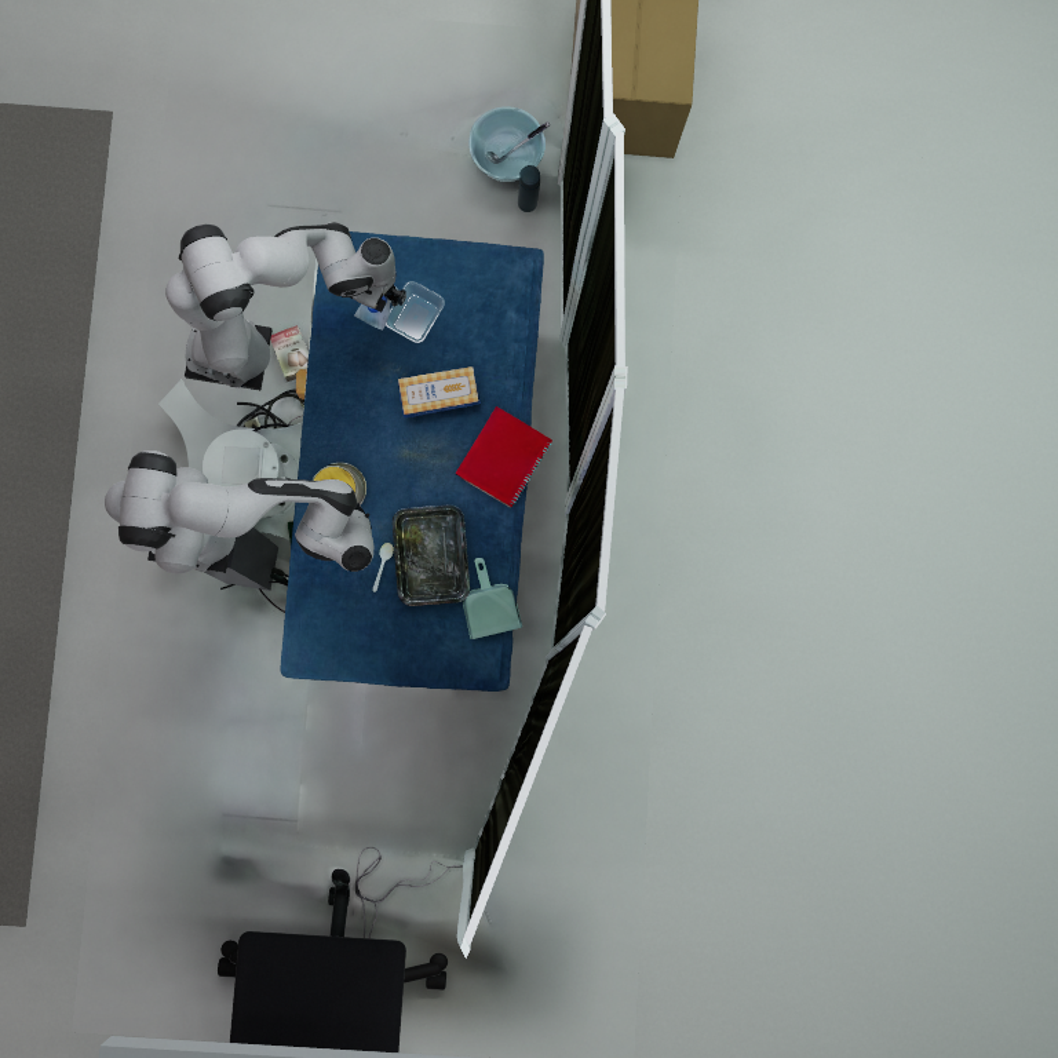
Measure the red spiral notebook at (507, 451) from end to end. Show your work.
True size ≈ 21.7 cm
Endpoints: (483, 491), (525, 423)
Size in the image = sqrt((525 - 483)^2 + (491 - 423)^2) = 80 px
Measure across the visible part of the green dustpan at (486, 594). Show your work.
True size ≈ 20.5 cm
Endpoints: (478, 558), (496, 633)
Size in the image = sqrt((496 - 478)^2 + (633 - 558)^2) = 77 px
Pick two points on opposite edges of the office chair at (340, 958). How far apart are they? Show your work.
True size ≈ 67.2 cm
Endpoints: (222, 952), (446, 965)
Size in the image = sqrt((446 - 222)^2 + (965 - 952)^2) = 224 px
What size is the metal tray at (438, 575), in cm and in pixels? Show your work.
True size ≈ 26.0 cm
Endpoints: (427, 507), (434, 604)
Size in the image = sqrt((434 - 427)^2 + (604 - 507)^2) = 97 px
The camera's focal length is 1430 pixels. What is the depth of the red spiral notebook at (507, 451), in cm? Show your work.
Distance = focal length * true size / size in the image = 1430 * 21.7 / 80 = 387.9 cm
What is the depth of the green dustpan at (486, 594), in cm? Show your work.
Distance = focal length * true size / size in the image = 1430 * 20.5 / 77 = 380.7 cm
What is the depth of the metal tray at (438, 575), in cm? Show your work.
Distance = focal length * true size / size in the image = 1430 * 26.0 / 97 = 383.3 cm
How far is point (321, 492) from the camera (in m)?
3.20
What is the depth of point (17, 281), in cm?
458.9
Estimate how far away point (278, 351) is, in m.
4.54
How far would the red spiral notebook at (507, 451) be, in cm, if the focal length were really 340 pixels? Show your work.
Distance = focal length * true size / size in the image = 340 * 21.7 / 80 = 92.2 cm
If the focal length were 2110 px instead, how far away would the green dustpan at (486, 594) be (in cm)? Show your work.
Distance = focal length * true size / size in the image = 2110 * 20.5 / 77 = 561.8 cm
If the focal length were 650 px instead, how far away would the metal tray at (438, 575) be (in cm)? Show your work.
Distance = focal length * true size / size in the image = 650 * 26.0 / 97 = 174.2 cm
